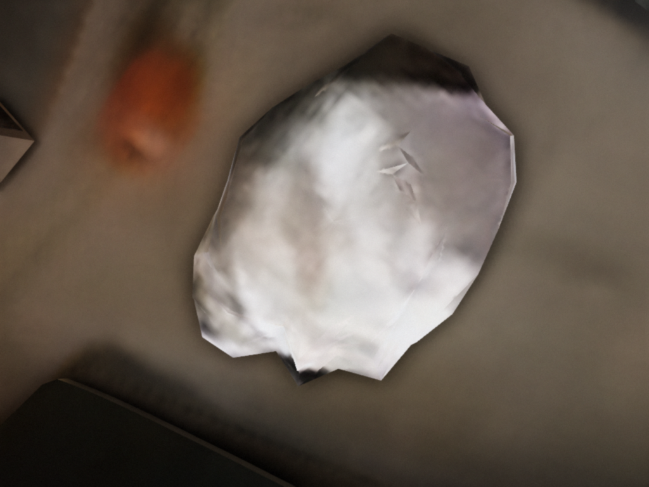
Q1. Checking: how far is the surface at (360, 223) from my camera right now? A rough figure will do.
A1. 15 centimeters from the camera.

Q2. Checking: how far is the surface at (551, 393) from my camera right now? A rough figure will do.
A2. 15 centimeters from the camera.

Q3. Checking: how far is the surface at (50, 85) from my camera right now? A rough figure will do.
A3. 18 centimeters from the camera.

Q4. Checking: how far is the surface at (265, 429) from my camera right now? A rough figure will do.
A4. 17 centimeters from the camera.

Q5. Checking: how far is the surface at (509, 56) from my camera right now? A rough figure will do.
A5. 16 centimeters from the camera.

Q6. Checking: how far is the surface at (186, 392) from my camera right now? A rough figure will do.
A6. 17 centimeters from the camera.

